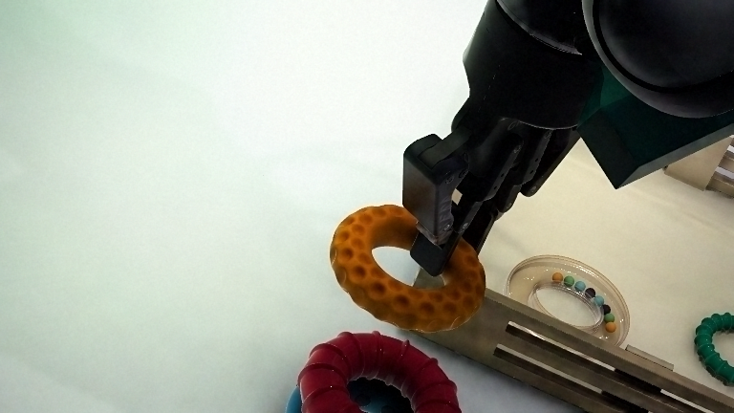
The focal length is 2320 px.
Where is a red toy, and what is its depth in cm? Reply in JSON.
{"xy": [397, 364], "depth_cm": 133.1}
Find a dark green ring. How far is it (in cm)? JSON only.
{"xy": [716, 361], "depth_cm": 148.7}
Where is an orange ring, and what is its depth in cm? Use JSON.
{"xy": [402, 232], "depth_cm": 128.0}
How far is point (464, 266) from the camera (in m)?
1.27
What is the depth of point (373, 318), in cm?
143.0
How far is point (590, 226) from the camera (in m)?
1.56
